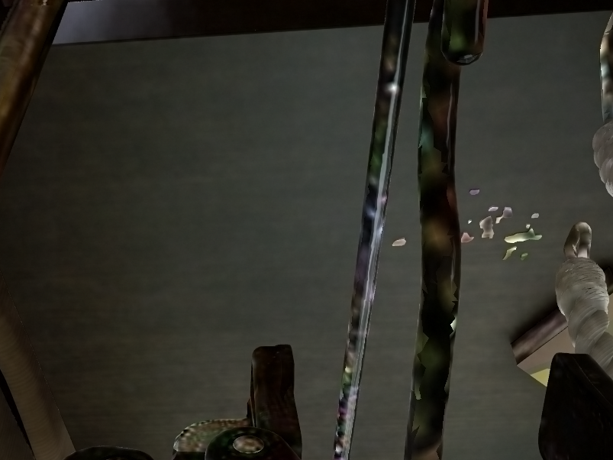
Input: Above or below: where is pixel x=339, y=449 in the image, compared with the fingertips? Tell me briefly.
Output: In the image, pixel x=339, y=449 is below the fingertips.
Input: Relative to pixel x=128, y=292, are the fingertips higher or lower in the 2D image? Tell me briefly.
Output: In the 2D image, the fingertips appear lower than pixel x=128, y=292.
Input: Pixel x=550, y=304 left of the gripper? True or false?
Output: False
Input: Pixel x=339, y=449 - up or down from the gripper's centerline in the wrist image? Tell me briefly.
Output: It has to go down to point at pixel x=339, y=449.
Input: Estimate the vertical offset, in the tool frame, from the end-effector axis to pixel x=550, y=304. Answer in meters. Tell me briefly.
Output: Go 0.126 m down.
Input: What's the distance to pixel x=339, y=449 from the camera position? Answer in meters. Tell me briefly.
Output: I'd say 0.341 m.
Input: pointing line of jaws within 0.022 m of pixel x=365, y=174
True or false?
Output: False
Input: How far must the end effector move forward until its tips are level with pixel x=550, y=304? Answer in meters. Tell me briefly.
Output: Looks like 0.376 m.
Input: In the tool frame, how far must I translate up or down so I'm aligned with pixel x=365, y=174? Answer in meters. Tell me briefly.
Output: The gripper should go 0.030 m down.
